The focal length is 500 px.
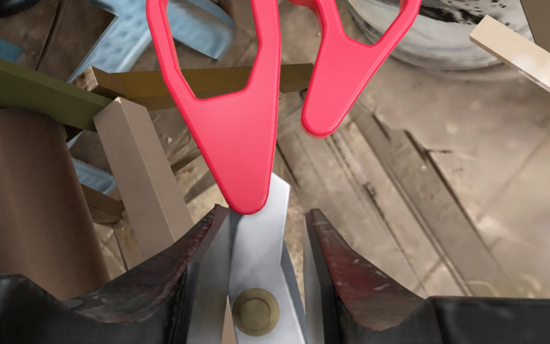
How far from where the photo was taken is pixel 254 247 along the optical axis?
0.147m

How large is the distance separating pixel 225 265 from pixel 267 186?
0.086ft

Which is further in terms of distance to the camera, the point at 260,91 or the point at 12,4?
the point at 12,4

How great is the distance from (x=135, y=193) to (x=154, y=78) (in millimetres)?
137

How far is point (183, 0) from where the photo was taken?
0.678 m

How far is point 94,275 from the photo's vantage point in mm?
311

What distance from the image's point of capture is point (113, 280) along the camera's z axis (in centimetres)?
8.9

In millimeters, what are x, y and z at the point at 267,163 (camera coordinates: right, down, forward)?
(-2, -2, 146)

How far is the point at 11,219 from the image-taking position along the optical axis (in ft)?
0.982

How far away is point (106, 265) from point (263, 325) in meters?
0.221

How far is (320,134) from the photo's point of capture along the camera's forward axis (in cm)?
14.6

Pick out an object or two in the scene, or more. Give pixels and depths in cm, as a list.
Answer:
- red handled scissors (249, 189): 14.6 cm

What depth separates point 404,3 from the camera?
150mm

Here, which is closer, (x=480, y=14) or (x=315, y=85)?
(x=315, y=85)

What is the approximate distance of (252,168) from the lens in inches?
5.75

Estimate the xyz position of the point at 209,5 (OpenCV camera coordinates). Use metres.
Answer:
(-0.096, -0.244, 0.727)

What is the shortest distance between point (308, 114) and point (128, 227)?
549 mm

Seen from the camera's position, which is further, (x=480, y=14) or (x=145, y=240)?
(x=480, y=14)
